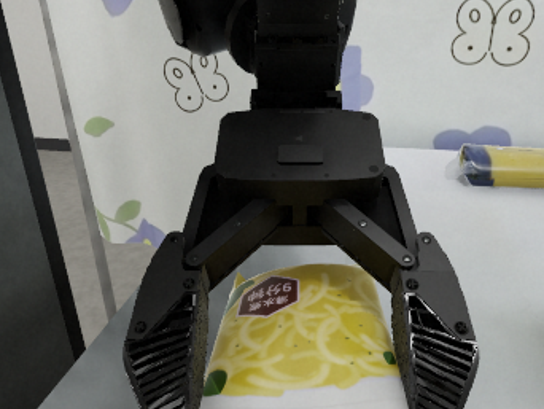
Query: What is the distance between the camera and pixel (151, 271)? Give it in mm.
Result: Close to 196 millimetres.
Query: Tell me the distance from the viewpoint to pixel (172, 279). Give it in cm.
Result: The camera is 19.3 centimetres from pixel (172, 279).
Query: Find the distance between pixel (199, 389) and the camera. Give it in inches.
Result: Somewhere near 7.1 inches.
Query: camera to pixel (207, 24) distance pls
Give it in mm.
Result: It's about 324 millimetres away.
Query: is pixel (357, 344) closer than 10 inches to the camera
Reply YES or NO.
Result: YES
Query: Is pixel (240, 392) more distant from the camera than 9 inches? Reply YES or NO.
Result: NO
